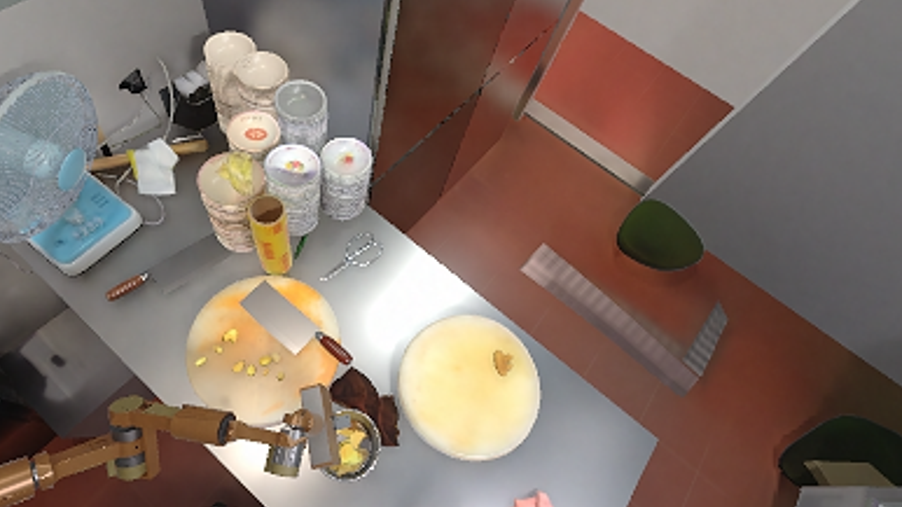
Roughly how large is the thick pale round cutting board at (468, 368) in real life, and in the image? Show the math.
Real size ≈ 36.5 cm
Opposite edges: (468, 315), (468, 460)
Apparent size = 460 − 315 = 145 px
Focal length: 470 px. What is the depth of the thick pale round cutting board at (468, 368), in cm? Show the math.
Depth = focal length × real size / apparent size = 470 × 36.5 / 145 = 118.3 cm
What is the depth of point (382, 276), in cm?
141.0
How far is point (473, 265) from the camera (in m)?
2.405
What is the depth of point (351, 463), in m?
1.151
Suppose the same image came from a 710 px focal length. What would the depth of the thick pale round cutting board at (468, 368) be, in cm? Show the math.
Depth = focal length × real size / apparent size = 710 × 36.5 / 145 = 178.7 cm
